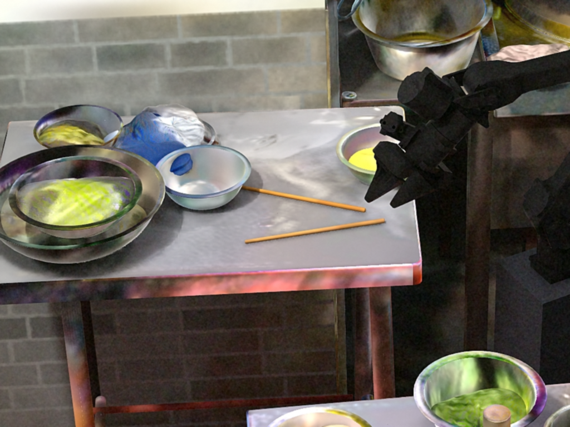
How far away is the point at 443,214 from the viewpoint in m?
4.400

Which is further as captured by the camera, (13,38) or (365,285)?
(13,38)

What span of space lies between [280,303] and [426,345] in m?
0.544

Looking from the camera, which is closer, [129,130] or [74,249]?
[74,249]

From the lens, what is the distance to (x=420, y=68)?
356.9cm

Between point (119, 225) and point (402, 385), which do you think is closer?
point (119, 225)

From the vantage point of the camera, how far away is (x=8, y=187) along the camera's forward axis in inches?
126.86

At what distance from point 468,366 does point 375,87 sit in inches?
37.61

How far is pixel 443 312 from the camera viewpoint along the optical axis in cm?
429.0

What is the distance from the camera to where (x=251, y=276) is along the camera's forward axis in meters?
3.087

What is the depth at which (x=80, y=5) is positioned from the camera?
11.097 feet

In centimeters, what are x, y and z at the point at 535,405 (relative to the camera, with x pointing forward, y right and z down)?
(267.8, 36.1, 27.6)

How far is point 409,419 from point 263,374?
1114 millimetres

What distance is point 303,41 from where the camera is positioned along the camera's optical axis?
11.274 ft

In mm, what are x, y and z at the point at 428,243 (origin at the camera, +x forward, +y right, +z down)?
(4519, 349, 74)

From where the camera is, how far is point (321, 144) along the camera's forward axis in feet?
11.168

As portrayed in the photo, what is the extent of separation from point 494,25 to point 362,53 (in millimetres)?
275

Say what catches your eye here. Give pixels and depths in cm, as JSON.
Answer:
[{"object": "brown wooden chopstick", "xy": [252, 188], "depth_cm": 328.1}, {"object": "round bowl", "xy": [217, 182], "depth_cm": 331.0}]
